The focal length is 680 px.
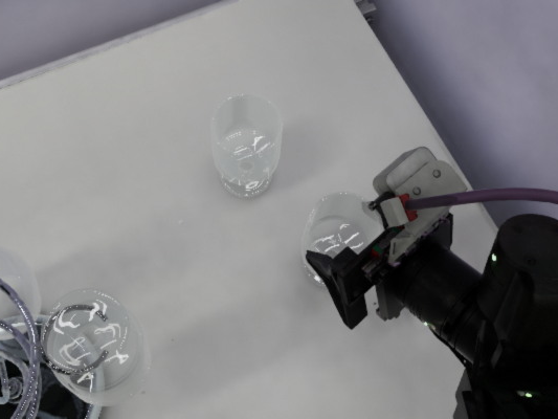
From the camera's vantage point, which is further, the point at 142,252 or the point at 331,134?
the point at 331,134

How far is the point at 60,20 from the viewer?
0.738m

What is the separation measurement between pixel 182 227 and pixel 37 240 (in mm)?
151

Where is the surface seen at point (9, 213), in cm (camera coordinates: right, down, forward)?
(-28.5, 0.4, 71.4)

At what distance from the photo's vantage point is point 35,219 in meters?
0.713

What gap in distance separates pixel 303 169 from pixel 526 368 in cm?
36.3

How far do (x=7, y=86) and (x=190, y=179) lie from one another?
24.0 centimetres

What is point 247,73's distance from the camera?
792 millimetres

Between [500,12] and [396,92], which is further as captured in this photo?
[396,92]

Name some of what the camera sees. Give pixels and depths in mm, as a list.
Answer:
- clear wine glass (248,170): 653 mm

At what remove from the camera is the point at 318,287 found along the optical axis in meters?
0.701

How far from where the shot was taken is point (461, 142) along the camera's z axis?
813mm

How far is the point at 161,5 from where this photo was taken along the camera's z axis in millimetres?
794

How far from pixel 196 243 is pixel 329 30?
31.1 centimetres

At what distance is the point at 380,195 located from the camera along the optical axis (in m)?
0.470

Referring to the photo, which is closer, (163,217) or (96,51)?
(163,217)

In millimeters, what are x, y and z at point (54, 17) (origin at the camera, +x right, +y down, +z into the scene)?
(-242, -208, 731)

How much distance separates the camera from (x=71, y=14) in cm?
73.8
